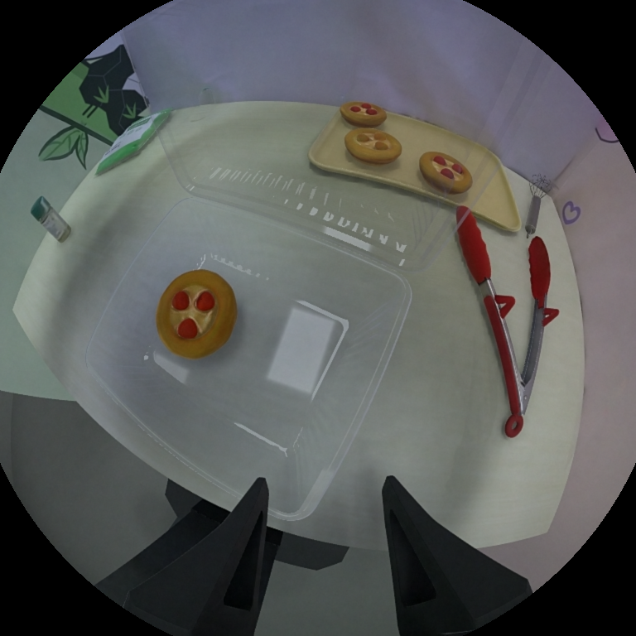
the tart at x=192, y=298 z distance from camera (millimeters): 174
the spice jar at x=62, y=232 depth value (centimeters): 22
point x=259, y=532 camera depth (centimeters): 7
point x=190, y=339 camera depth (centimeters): 16
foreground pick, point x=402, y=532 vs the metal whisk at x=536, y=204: point x=402, y=532
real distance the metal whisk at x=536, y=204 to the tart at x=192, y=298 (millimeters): 471
